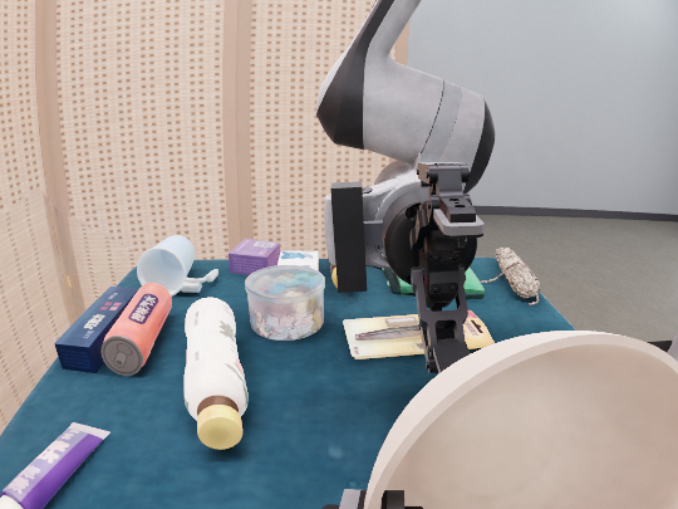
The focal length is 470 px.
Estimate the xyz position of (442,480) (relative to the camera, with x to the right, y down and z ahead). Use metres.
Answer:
(0.039, 0.089, 0.166)

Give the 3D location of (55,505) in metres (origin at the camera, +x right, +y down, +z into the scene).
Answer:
(-0.257, 0.214, 0.320)

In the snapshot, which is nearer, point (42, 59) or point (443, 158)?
point (443, 158)

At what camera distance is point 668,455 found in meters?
0.128

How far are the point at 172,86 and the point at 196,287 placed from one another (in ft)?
1.997

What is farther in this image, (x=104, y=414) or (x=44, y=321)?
(x=44, y=321)

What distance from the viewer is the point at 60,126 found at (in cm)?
101.7

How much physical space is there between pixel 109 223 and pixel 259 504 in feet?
3.272

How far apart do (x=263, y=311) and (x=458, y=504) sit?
442 mm

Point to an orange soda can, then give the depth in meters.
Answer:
(126, 333), 0.499 meters

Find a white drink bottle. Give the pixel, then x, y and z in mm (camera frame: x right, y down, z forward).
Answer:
(214, 348), at (-129, 95, 461)

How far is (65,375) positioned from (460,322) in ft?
1.564

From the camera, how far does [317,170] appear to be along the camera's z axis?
3.982ft

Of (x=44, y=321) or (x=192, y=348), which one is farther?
(x=44, y=321)

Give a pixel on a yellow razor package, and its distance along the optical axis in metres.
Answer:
[399, 341], 0.580 metres

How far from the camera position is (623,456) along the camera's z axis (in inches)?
5.83

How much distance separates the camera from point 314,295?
0.587 m

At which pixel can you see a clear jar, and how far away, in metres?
(273, 327), 0.586 metres

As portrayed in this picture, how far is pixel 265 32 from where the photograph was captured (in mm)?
1056

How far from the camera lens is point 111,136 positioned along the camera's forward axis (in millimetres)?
1061

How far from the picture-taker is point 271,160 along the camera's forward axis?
1176mm

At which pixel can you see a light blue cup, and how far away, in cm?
[170,269], 79.7 cm

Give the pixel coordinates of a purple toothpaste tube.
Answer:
(79, 443)
